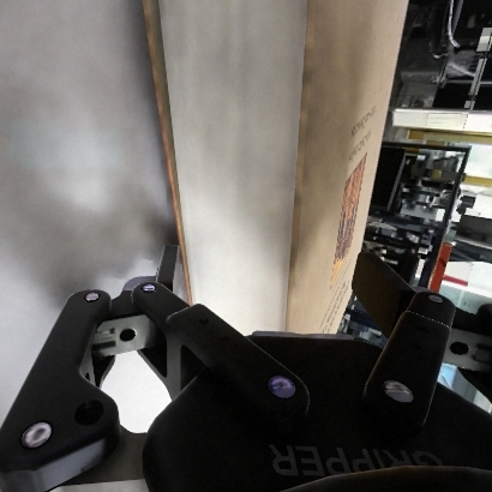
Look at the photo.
**Question:** In the direction the gripper is pointing, how far off is the point at (366, 142)? (Unit: cm) Roughly is fine.
**Answer:** 4 centimetres

**Question:** Is the arm lined up on the point at (366, 142), give or take 4 centimetres? Write 1 for yes and 0 for no.
**Answer:** 0

